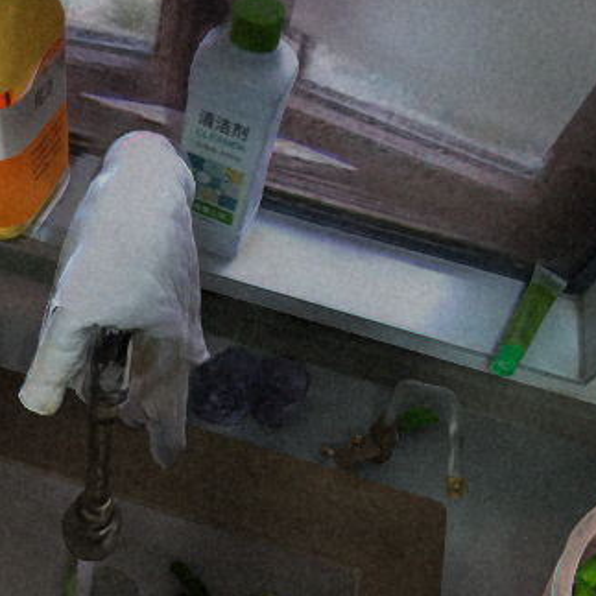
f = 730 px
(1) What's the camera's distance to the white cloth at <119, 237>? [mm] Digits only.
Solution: 332
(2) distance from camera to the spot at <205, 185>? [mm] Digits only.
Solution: 651
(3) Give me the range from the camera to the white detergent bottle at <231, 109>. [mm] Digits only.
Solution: 583
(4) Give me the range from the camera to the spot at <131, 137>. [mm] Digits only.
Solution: 376
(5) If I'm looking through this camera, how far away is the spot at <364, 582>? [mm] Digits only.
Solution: 831
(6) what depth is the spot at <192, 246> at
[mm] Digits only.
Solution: 371
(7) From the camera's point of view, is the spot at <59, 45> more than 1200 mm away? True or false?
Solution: False.
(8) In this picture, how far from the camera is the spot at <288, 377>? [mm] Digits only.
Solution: 689
